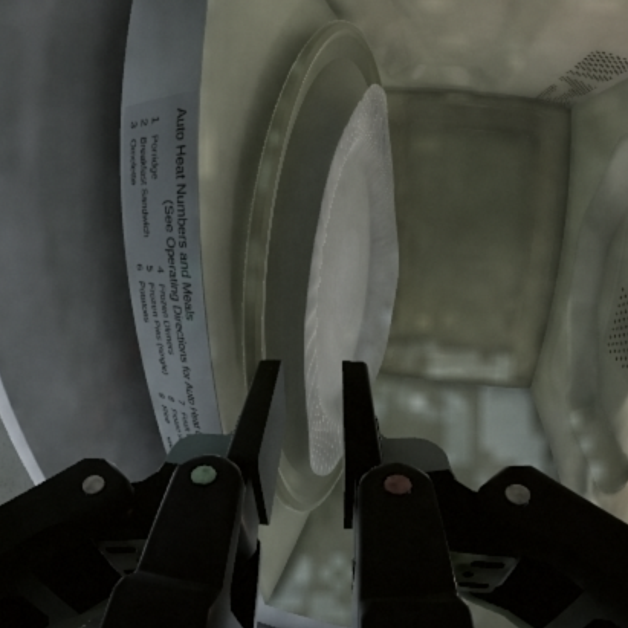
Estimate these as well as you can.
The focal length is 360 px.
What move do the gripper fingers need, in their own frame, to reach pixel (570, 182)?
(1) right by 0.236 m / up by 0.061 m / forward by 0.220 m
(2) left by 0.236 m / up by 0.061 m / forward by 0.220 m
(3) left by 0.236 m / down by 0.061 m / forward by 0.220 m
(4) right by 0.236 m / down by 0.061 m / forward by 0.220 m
1
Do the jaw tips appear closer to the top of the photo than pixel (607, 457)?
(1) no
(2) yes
2
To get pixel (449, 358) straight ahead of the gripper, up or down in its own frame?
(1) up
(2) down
2
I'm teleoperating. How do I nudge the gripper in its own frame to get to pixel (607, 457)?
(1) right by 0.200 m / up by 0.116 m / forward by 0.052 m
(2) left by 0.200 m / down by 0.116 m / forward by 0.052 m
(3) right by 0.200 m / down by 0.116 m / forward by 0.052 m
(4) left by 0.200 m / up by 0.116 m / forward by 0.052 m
3
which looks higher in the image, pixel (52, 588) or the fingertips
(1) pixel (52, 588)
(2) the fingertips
2
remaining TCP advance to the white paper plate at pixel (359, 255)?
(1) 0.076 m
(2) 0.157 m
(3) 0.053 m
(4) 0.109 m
2
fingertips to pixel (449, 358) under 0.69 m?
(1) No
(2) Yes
2
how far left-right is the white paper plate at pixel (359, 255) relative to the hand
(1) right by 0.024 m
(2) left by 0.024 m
1
